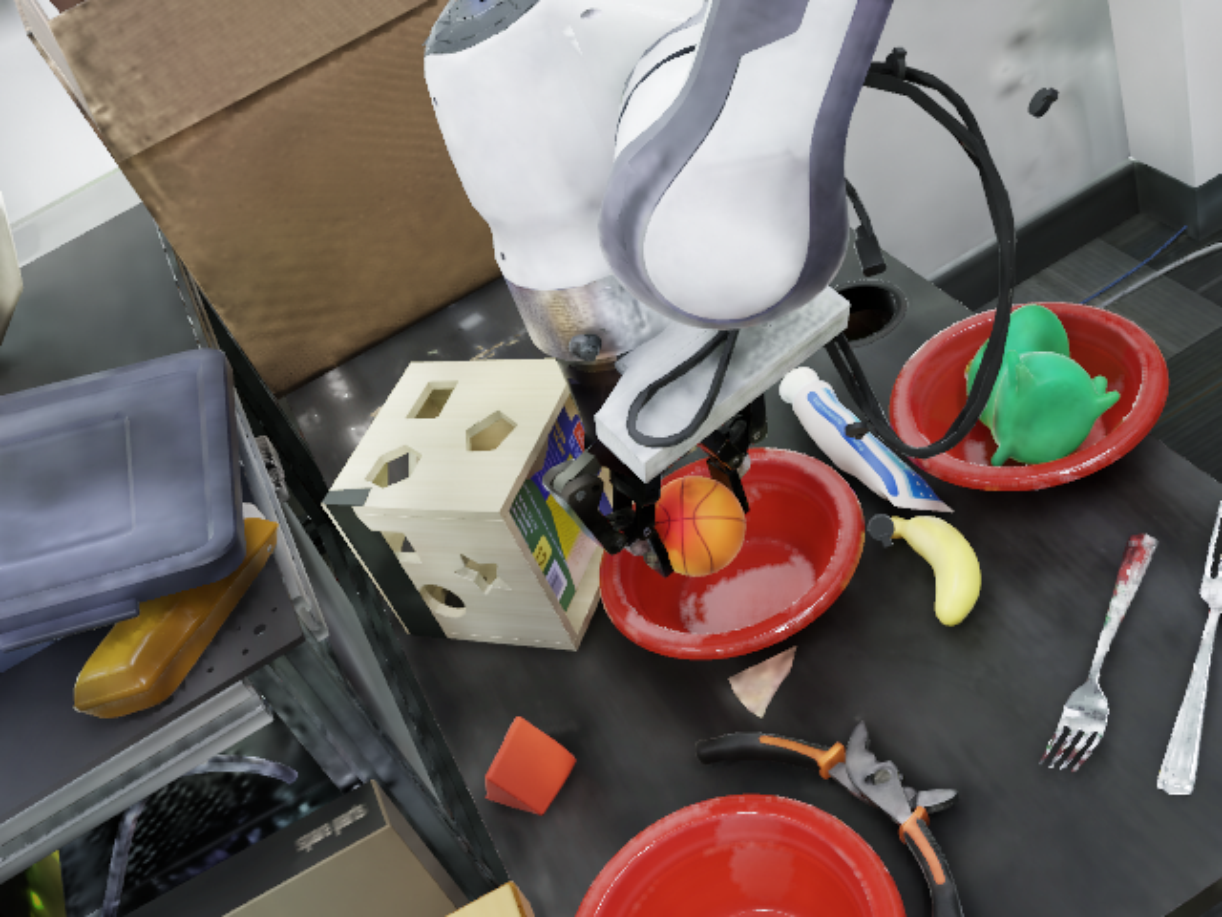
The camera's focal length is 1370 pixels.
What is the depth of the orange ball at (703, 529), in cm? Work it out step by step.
Actual span ≈ 5.9 cm
Edges: (680, 477), (721, 569)
Span in the image = √((721 - 680)² + (569 - 477)²) = 101 px
Depth = focal length × actual span / span in the image = 1370 × 5.9 / 101 = 80.0 cm
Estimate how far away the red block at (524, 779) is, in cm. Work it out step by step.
Actual span ≈ 4.8 cm
Edges: (511, 806), (547, 735)
Span in the image = √((547 - 511)² + (806 - 735)²) = 80 px
Depth = focal length × actual span / span in the image = 1370 × 4.8 / 80 = 82.2 cm
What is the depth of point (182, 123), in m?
1.115
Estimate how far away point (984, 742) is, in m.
0.777
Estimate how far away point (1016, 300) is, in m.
2.163
